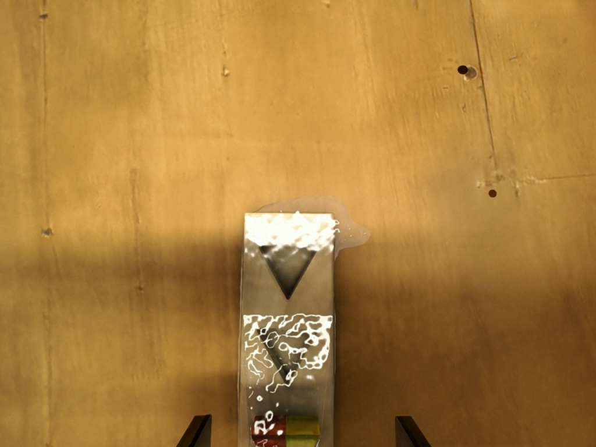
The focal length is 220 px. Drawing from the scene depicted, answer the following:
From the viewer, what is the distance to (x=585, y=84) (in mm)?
159

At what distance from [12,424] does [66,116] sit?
19.9 cm

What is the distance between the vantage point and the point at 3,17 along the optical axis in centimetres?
15.8

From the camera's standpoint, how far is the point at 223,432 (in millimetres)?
140

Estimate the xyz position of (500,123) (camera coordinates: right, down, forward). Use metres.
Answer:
(0.141, -0.070, 0.156)

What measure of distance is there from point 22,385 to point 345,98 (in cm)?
28.0

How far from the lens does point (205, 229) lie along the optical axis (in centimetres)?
14.9

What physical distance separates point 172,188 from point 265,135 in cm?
7.2

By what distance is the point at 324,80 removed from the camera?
15.7 cm

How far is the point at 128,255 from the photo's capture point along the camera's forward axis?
14.7 cm

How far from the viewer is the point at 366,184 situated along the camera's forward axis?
15.2 cm

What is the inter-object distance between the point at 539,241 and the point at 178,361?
9.88 inches

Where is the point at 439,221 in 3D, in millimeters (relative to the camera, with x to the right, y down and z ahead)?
(96, -1, 151)

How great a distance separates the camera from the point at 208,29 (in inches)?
6.26
